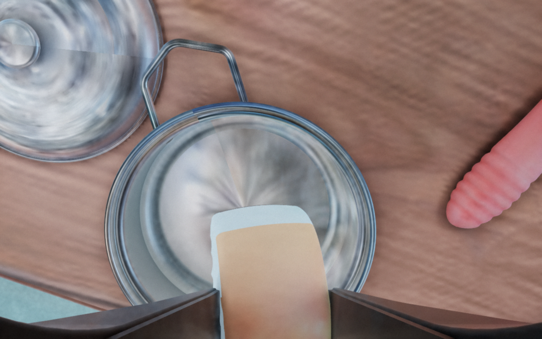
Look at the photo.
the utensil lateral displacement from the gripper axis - Right by 8.6 cm
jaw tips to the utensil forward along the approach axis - 6.7 cm
